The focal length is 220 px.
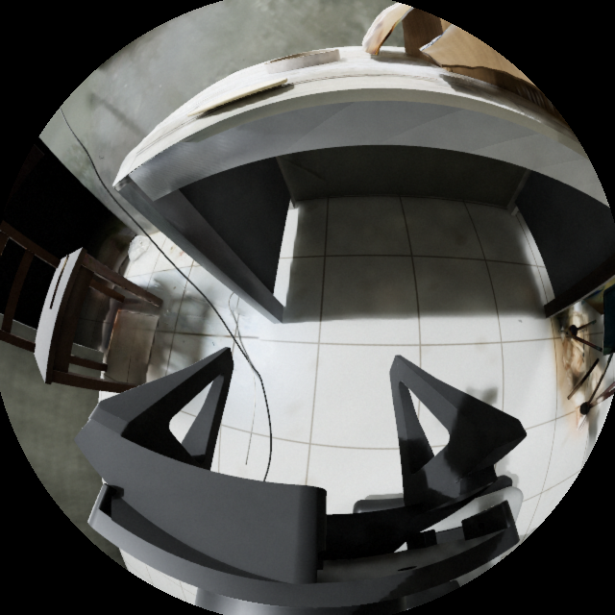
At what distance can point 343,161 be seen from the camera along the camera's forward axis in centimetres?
68.6

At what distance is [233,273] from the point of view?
438mm

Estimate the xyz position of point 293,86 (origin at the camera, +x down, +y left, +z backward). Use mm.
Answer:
(-184, 12, -117)

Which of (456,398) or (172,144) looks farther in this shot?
(172,144)

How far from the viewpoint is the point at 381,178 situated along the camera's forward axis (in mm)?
731

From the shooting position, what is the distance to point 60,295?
404 millimetres

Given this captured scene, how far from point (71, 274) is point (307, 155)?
93.8cm

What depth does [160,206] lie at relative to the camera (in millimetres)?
238

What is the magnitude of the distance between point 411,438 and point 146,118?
106.1 cm

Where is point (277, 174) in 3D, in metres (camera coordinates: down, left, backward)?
(-0.461, 0.105, -0.661)

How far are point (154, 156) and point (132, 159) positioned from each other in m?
0.071

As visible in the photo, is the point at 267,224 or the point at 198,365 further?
the point at 267,224

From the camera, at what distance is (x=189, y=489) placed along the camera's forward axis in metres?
0.030

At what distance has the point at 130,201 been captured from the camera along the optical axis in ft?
0.668

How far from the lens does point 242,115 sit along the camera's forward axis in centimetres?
12.8

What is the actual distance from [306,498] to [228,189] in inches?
19.61

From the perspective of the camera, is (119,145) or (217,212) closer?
(217,212)
